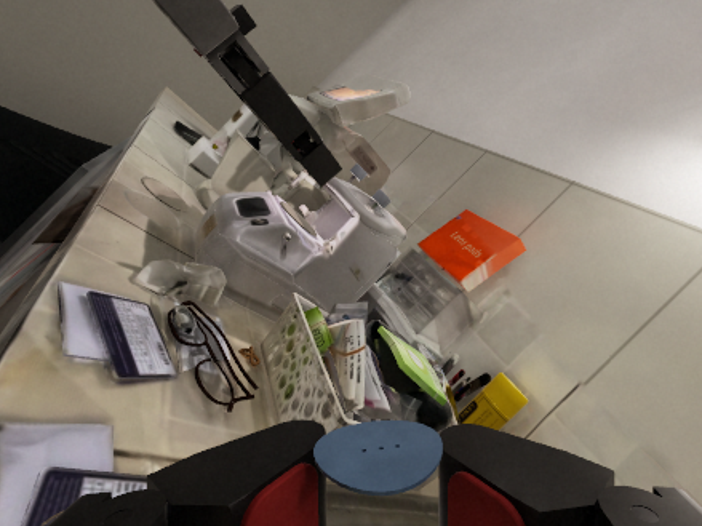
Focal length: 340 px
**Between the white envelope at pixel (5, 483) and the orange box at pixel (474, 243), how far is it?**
674 mm

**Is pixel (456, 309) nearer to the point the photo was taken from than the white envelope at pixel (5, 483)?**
No

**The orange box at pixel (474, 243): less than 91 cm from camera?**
Yes

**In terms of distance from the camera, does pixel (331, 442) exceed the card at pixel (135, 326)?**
No

